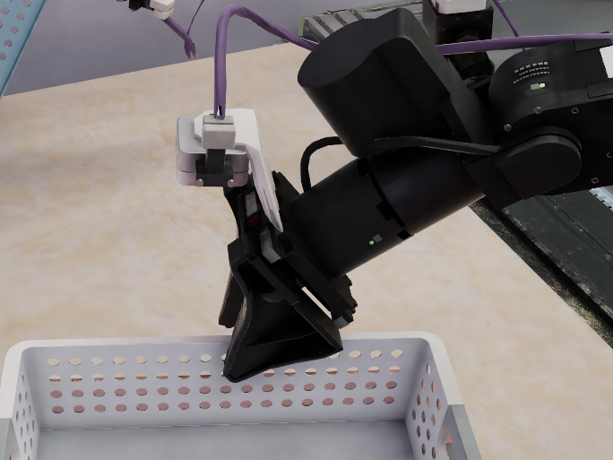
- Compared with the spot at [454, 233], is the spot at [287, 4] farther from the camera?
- yes
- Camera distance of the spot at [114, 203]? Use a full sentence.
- The distance between the lens and the spot at [114, 203] is 98.8 cm.
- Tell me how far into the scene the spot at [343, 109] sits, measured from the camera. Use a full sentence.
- The distance from the camera to the spot at [343, 109] is 51.6 cm.
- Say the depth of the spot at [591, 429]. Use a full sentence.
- The spot at [591, 429] appears at a camera distance of 81.6 cm.
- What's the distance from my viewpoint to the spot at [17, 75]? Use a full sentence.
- The scene depth at the spot at [17, 75] is 118.7 cm.
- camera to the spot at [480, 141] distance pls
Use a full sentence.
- From the lens, the spot at [480, 141] is about 53.8 cm away.
